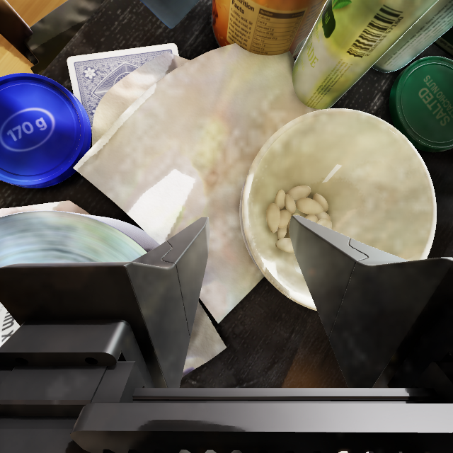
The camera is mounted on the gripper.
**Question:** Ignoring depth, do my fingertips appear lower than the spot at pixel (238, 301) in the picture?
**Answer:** No.

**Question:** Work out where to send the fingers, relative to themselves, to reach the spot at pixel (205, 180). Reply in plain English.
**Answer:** The arm brings its fingertips to the spot at pixel (205, 180) by translating the gripper 3.0 cm left, 0.5 cm up and 6.6 cm forward.

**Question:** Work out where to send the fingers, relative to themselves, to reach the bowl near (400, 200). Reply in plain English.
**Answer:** The arm brings its fingertips to the bowl near (400, 200) by translating the gripper 10.2 cm right, 0.3 cm up and 3.0 cm forward.

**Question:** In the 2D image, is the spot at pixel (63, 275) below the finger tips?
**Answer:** Yes.

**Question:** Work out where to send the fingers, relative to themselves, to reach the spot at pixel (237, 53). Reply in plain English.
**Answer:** The arm brings its fingertips to the spot at pixel (237, 53) by translating the gripper 0.5 cm left, 9.4 cm up and 10.9 cm forward.

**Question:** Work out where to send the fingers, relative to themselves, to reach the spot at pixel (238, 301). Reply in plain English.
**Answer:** The arm brings its fingertips to the spot at pixel (238, 301) by translating the gripper 0.3 cm left, 8.0 cm down and 1.8 cm forward.

